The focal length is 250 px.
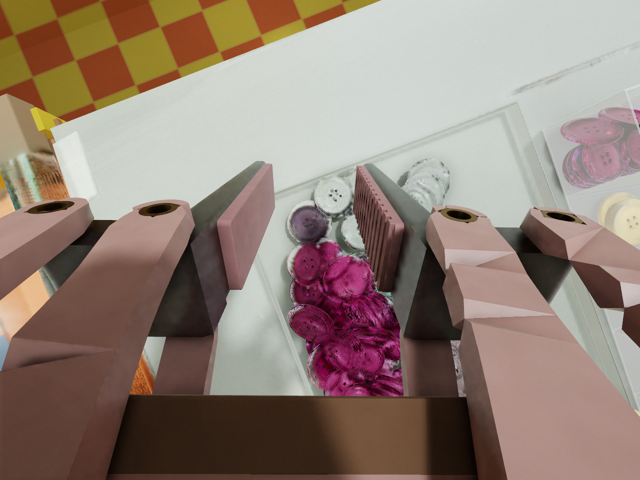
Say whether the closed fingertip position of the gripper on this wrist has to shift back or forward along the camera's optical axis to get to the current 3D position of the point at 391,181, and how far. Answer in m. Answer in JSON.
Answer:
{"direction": "back", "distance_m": 0.027}

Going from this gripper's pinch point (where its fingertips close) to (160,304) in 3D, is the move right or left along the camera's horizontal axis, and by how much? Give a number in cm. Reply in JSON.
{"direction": "left", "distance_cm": 2.8}

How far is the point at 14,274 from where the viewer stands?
0.103ft

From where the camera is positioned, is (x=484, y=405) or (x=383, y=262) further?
(x=383, y=262)

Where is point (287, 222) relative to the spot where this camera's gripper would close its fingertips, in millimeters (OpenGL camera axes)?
(-18, -11, -51)

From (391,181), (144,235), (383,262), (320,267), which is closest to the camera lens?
(144,235)

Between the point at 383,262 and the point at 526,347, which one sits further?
the point at 383,262

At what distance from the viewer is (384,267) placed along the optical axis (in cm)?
6.1

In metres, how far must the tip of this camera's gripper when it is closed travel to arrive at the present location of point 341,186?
0.053

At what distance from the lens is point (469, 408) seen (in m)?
0.020

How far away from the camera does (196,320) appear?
5.0 centimetres

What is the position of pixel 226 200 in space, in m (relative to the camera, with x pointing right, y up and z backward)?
(-0.023, 0.010, -0.063)

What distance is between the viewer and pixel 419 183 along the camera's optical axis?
149mm

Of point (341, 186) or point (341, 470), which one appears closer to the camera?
point (341, 470)

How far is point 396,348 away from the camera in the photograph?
14.3 cm

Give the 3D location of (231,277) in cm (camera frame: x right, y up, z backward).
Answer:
(-2.1, -0.9, -6.1)

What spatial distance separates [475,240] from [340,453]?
0.105ft

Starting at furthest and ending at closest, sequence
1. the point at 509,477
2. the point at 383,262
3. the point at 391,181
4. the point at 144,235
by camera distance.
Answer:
the point at 391,181
the point at 383,262
the point at 144,235
the point at 509,477

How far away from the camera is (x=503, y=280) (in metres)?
0.029

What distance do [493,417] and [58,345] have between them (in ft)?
0.106

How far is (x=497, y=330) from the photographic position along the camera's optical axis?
2.2cm

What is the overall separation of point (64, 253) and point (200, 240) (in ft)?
0.071

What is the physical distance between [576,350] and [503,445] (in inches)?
0.48

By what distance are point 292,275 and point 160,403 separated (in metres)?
0.126

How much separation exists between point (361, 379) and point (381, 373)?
0.013 m

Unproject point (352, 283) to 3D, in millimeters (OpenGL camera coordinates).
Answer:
(19, -25, -147)

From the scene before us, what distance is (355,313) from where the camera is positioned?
0.147m
